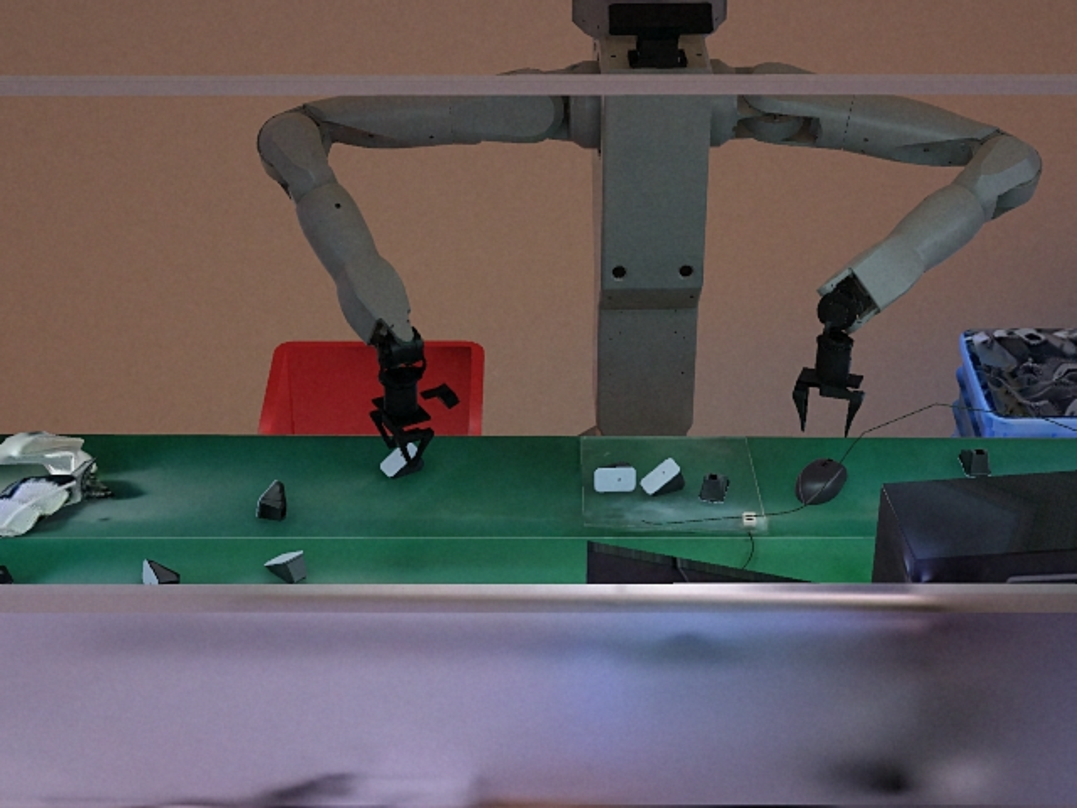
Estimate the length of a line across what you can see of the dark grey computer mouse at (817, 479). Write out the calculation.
Physical size ≈ 7.3 cm
Edges: (804, 466), (834, 496)
Apparent size = √((834 - 804)² + (496 - 466)²) = 42 px
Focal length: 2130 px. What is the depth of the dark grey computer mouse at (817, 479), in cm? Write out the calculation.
Distance from the camera = focal length × physical size / apparent size = 2130 × 7.3 / 42 = 370.2 cm
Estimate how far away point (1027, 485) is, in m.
2.98
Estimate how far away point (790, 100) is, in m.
3.71
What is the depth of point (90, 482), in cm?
368.0
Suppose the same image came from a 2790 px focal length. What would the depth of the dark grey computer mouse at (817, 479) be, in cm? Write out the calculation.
Distance from the camera = focal length × physical size / apparent size = 2790 × 7.3 / 42 = 484.9 cm
